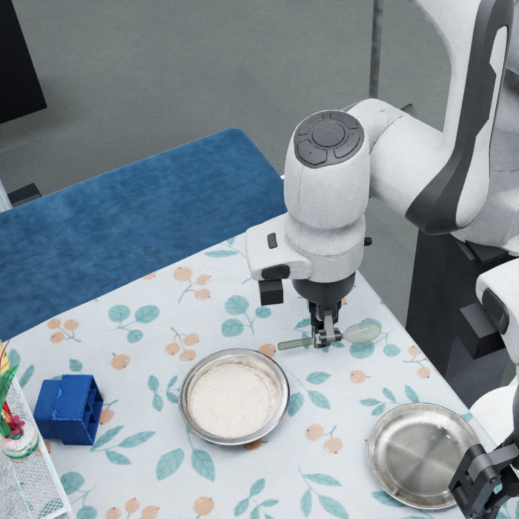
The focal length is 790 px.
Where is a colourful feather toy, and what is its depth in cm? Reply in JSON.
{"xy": [12, 435], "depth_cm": 81.2}
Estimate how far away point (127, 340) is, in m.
1.066
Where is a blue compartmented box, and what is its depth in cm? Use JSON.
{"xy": [79, 399], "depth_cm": 93.6}
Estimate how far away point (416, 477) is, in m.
0.934
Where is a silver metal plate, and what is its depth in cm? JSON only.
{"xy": [408, 453], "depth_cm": 95.4}
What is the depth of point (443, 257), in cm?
124.0
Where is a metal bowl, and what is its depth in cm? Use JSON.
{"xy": [213, 359], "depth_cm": 100.1}
